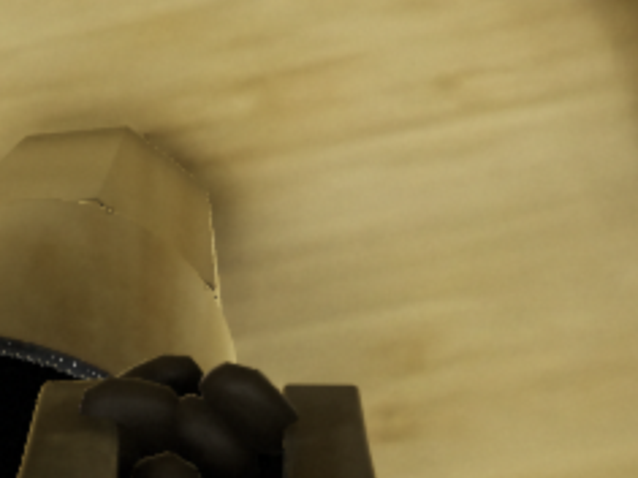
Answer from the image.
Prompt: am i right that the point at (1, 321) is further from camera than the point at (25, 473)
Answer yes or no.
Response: yes

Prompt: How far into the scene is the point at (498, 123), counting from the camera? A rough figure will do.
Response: 0.30 m

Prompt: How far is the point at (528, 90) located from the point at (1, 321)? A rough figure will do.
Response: 0.15 m

